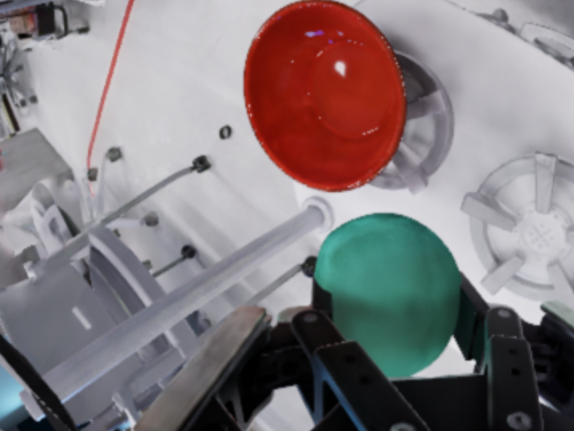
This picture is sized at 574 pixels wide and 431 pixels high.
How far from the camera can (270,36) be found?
0.324 meters

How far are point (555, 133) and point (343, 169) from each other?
0.590 ft

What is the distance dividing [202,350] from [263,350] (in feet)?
0.073

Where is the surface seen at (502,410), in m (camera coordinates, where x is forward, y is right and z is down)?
(0.069, 0.045, 0.040)

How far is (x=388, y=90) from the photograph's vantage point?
1.047ft

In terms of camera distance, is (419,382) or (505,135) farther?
(505,135)

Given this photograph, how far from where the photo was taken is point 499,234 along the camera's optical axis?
31.6cm

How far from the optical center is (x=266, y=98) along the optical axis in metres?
0.368

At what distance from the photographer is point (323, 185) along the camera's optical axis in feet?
1.114

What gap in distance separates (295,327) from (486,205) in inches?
9.58

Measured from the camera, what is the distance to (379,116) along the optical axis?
13.18 inches

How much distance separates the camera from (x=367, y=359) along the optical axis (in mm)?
92

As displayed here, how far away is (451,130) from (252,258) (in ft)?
0.694

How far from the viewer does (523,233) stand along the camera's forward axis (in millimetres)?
293

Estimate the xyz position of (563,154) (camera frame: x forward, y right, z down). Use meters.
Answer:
(0.261, 0.211, -0.055)

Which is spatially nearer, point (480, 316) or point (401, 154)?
point (480, 316)

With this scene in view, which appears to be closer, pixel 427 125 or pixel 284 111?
pixel 427 125
